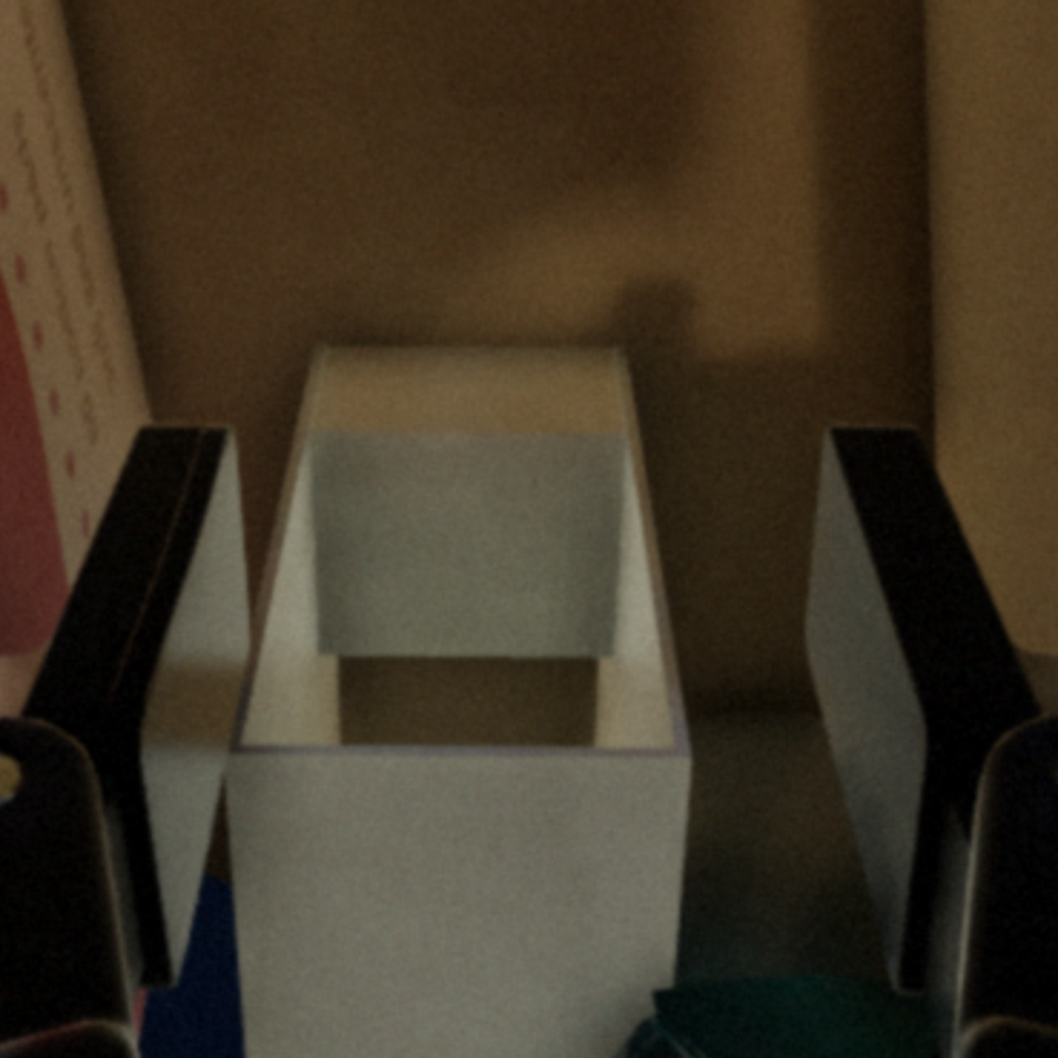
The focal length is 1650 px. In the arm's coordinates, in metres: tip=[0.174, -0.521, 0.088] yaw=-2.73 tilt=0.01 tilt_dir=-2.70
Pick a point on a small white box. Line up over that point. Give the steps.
Small white box: at (497, 483)
Going straight down, the gripper lands at: (512, 233)
Gap right in the picture: about -0.003 m
Gap up in the picture: about -0.021 m
Picture right, in the arm's axes = (cos(yaw), sin(yaw)) = (cos(-2.73), sin(-2.73)) = (-0.916, -0.400)
Picture up, in the arm's axes = (-sin(yaw), cos(yaw)) = (0.400, -0.916)
Move = gap right * picture right + gap up * picture up = -0.003 * (-0.916, -0.400) + (-0.021) * (0.400, -0.916) = (-0.006, 0.020) m
Target = tip + move = (0.174, -0.521) + (-0.006, 0.020) = (0.168, -0.501) m
Distance to move = sqrt((-0.006)^2 + 0.020^2) = 0.021 m
Already lined up (within 0.02 m)? 0.021 >= 0.02, so no
